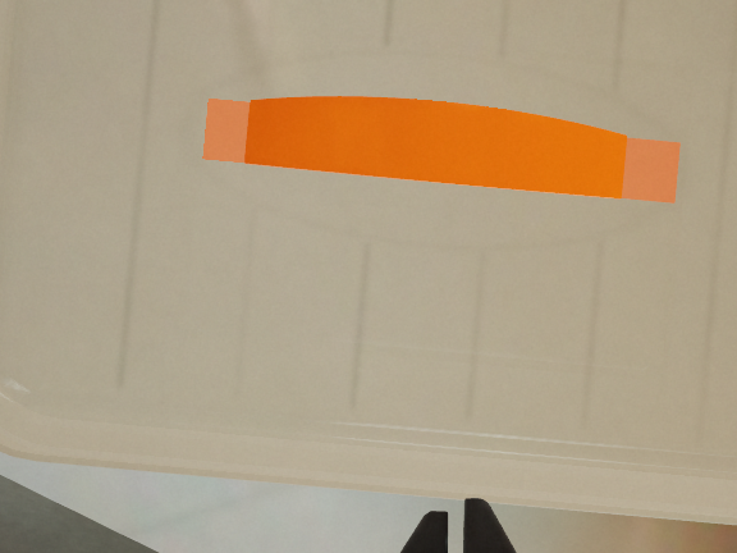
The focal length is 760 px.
What forward distance along the tool axis separates the fingertips from the spot at pixel (x=22, y=510)? Roughly is fine.
19 cm
Where is the spot at pixel (x=379, y=99) relative to my fingertips, in my own frame? Roughly is fine.
left by 3 cm, then up by 4 cm, then forward by 16 cm
sideways offset the spot at pixel (x=22, y=510) vs gripper
Roughly is fine.
left by 21 cm
